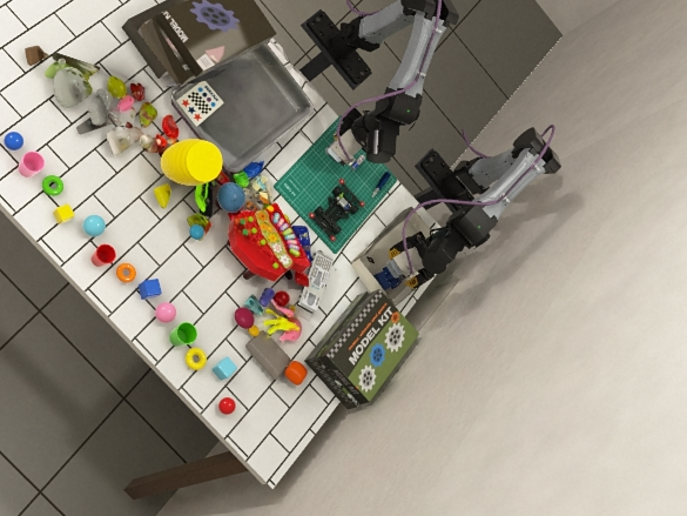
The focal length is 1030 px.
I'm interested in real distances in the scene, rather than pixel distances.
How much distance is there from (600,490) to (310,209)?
4.039 ft

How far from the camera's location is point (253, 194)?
2.367 m

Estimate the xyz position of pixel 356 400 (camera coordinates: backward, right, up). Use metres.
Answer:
(-2.317, 0.029, -0.317)

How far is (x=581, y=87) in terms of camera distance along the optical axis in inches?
131.10

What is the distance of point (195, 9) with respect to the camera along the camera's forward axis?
222.6 centimetres

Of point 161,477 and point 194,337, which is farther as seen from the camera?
point 161,477

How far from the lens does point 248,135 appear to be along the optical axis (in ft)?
7.899

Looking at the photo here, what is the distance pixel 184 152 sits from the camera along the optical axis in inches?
84.25

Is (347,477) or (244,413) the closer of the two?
(347,477)

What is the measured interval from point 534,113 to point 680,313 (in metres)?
2.014

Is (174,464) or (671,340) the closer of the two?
(671,340)

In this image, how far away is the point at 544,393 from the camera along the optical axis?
67.79 inches

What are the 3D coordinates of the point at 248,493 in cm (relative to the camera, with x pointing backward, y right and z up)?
(-242.7, -22.0, -54.5)

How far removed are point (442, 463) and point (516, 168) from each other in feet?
2.497

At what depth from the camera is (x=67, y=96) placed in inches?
85.12

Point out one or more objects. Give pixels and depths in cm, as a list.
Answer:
- green cutting mat (307, 195): 244.9 cm
- model kit box (374, 356): 232.9 cm
- black toy car chassis (328, 220): 243.9 cm
- light grey slotted box (308, 302): 234.6 cm
- toy carton (207, 26): 223.0 cm
- pale grey rounded blob (78, 86): 219.2 cm

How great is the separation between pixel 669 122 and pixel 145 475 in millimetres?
1661

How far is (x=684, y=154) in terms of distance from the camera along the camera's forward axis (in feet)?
7.061
